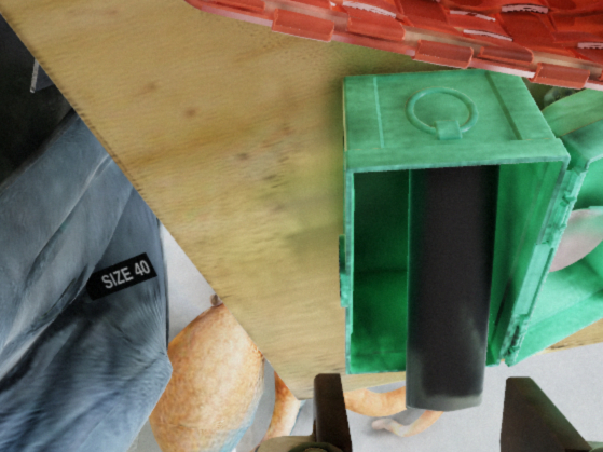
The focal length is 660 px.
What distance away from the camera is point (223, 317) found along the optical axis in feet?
3.388

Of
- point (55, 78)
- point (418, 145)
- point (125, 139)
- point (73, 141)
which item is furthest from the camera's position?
point (73, 141)

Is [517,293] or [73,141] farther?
[73,141]

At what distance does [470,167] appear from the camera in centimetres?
26.2

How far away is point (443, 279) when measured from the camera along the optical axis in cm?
28.3

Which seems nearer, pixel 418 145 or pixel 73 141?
pixel 418 145

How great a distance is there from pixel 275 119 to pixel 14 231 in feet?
0.703

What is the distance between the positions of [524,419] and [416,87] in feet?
0.472

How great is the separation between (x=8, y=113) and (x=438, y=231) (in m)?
0.447

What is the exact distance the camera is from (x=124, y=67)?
0.843ft

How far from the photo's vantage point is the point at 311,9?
0.149 m

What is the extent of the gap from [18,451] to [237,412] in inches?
23.02

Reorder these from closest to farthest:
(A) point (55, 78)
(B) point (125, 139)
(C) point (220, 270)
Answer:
(A) point (55, 78)
(B) point (125, 139)
(C) point (220, 270)

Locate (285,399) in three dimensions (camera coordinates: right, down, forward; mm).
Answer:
(-26, 276, 1045)

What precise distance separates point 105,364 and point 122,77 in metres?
0.342

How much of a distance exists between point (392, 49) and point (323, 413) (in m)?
0.084

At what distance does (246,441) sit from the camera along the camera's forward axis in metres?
1.230

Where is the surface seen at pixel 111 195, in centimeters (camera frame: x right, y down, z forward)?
(-16.2, -2.6, 56.4)

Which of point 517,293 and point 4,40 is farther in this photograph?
point 4,40

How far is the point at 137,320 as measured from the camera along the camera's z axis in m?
0.582

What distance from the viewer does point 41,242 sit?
0.444 m

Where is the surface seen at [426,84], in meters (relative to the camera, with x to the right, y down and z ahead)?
(0.049, -0.055, 0.255)

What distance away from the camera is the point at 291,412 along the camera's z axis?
104.7cm
